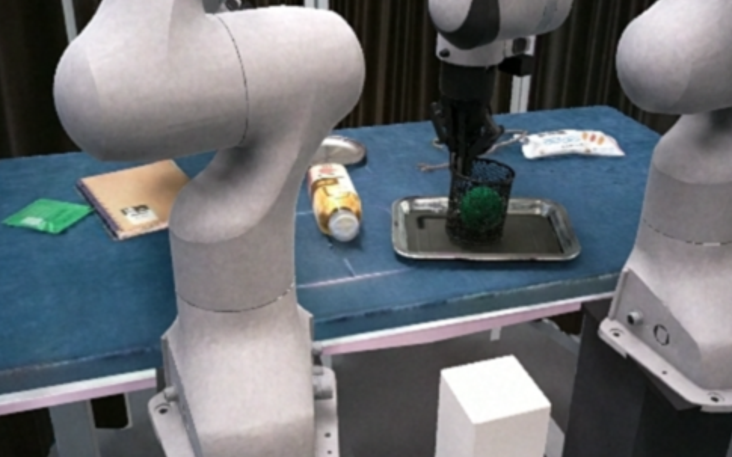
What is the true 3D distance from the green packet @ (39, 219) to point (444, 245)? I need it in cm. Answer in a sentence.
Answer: The estimated distance from point (444, 245) to the green packet @ (39, 219) is 57.0 centimetres.
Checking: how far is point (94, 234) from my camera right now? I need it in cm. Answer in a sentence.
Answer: The camera is separated from point (94, 234) by 113.0 centimetres.
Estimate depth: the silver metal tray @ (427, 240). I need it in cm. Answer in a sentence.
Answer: The distance between the lens and the silver metal tray @ (427, 240) is 111.9 centimetres.
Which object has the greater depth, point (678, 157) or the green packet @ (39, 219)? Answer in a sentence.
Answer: Depth comparison of point (678, 157) and the green packet @ (39, 219): the farther is the green packet @ (39, 219).
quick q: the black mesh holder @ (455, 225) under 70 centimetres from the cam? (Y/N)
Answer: N
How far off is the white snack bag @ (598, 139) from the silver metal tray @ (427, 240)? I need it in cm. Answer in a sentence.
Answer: The silver metal tray @ (427, 240) and the white snack bag @ (598, 139) sit about 47.7 centimetres from each other.
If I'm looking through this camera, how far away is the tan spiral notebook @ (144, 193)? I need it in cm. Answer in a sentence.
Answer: Measured from the camera, the tan spiral notebook @ (144, 193) is 121.8 centimetres away.
